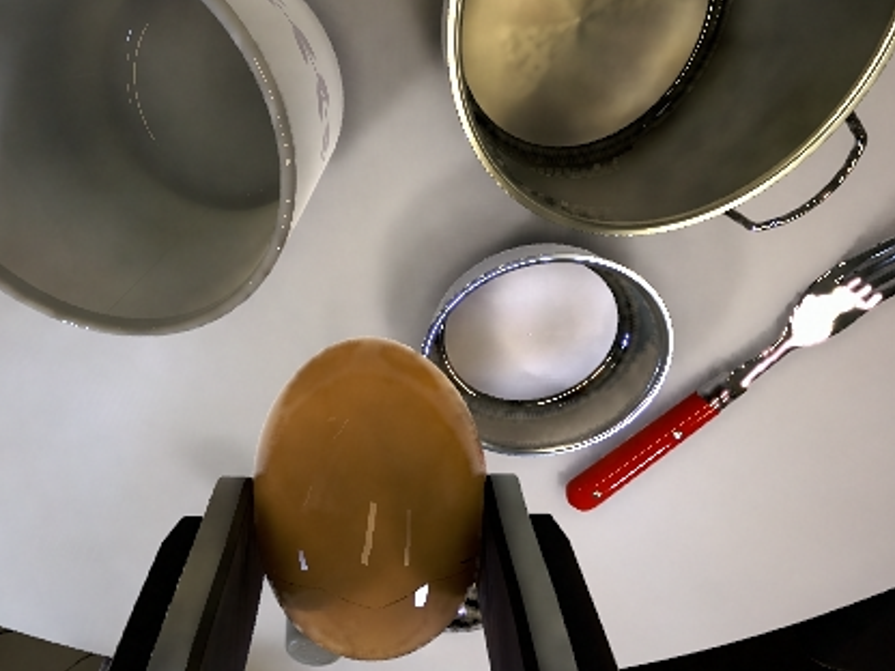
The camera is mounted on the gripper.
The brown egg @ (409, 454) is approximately 38 mm in width.
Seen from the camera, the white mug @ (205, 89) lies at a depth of 174 mm.
